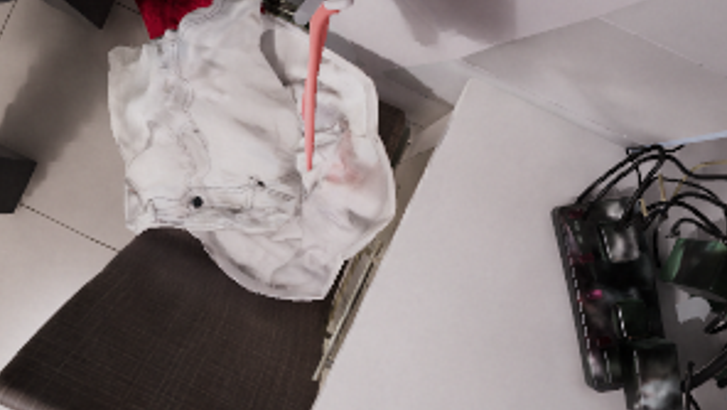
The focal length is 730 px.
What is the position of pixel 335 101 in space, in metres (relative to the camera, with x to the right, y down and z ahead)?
(-0.043, -0.151, 1.064)

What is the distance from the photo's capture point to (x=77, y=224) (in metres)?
1.73

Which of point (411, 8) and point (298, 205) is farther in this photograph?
point (298, 205)

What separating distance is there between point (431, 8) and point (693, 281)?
44.2cm

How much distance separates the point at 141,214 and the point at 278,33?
33.3cm

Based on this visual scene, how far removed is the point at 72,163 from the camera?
172.4 cm

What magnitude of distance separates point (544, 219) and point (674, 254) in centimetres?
16.3

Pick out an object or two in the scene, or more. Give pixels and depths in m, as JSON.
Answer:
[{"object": "power strip", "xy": [634, 359], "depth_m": 0.889}, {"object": "white laundry bag", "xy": [377, 224], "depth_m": 1.073}, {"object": "crumpled white cloth", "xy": [234, 131], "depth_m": 1.048}]

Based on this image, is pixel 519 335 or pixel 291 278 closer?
pixel 519 335

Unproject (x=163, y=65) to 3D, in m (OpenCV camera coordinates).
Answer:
(-0.277, -0.193, 0.979)

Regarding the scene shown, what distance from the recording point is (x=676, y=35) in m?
0.58

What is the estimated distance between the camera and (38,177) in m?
1.72

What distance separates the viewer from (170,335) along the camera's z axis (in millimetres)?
999

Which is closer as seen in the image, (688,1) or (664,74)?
(688,1)

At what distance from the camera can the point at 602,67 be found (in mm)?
713

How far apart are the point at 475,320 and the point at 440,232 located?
12.1cm

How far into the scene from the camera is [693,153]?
970 millimetres

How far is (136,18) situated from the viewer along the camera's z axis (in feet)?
5.69
